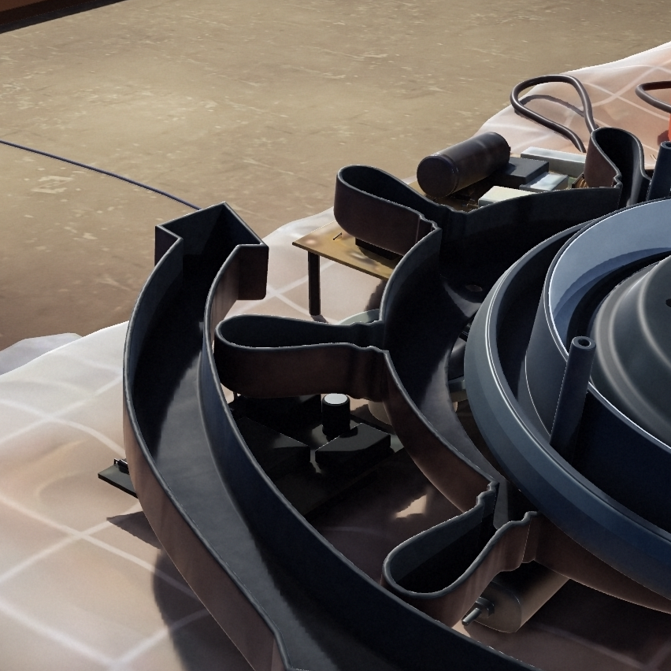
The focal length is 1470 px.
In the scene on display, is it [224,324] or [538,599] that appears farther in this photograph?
[224,324]

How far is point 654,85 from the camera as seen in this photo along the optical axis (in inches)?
29.23

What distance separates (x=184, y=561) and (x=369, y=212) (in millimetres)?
178

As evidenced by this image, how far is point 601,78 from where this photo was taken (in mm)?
782

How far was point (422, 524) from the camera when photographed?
0.429 metres

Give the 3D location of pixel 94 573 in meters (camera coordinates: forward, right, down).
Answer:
(0.397, -0.065, 0.065)

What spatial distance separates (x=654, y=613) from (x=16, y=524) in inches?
7.06

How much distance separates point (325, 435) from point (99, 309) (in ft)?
4.607

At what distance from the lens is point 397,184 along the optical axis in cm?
51.4

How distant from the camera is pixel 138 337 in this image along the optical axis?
17.25 inches

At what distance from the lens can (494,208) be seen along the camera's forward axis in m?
0.505

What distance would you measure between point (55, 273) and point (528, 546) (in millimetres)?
1608

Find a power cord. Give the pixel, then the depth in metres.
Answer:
(563, 128), 0.706 metres

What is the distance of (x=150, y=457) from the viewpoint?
37.7 cm

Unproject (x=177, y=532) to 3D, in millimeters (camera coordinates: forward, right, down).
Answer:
(366, -39, 49)

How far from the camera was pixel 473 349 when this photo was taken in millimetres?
416

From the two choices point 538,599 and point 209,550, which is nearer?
point 209,550

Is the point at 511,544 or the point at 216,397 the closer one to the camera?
the point at 511,544
